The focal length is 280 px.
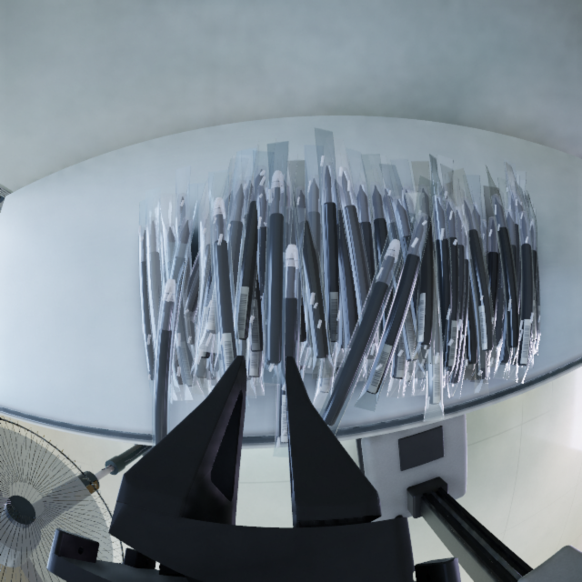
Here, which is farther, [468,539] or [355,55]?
[468,539]

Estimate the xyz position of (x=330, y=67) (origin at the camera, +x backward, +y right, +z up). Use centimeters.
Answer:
(-18.0, 3.2, 18.1)

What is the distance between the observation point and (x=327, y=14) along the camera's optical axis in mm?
128

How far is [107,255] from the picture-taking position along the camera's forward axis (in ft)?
0.687

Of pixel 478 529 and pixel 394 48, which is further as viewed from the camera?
pixel 478 529

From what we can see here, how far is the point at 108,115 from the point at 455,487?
5.022ft

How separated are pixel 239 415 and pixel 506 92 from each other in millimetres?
351

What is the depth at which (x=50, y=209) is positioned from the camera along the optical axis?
22.2cm

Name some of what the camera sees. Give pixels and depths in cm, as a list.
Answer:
- black pen (275,346): 15.6 cm

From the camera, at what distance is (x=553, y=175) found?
0.747ft

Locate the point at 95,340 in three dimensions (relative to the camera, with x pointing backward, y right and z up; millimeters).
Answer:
(-196, -163, -41)

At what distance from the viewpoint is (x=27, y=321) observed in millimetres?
199

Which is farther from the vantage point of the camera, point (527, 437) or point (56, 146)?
point (527, 437)

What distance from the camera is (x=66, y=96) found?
0.149m

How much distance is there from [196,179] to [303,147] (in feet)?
0.315

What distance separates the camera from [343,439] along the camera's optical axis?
183 mm

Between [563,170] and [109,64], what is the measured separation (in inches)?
20.22

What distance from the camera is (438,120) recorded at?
238 mm
